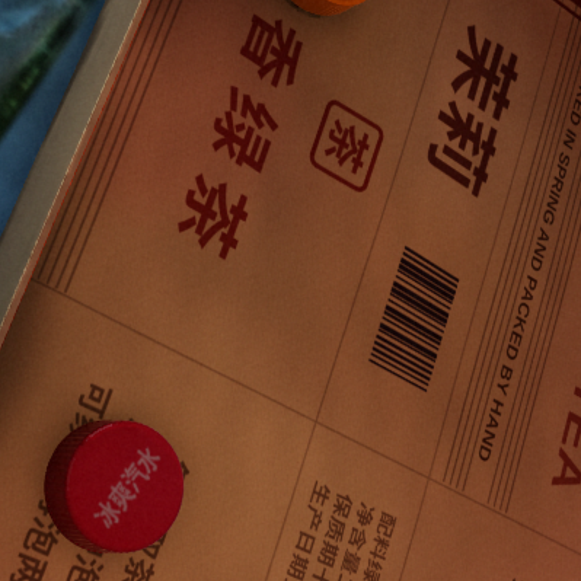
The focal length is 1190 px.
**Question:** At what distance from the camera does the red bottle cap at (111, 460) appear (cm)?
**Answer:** Around 26.5 centimetres

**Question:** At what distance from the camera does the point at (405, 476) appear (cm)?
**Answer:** Around 32.4 centimetres

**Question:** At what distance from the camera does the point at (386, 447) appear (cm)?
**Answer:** Around 32.2 centimetres

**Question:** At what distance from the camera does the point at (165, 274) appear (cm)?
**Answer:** Around 29.3 centimetres

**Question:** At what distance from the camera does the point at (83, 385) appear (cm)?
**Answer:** Around 27.7 centimetres

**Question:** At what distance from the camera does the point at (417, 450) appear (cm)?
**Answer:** Around 32.8 centimetres

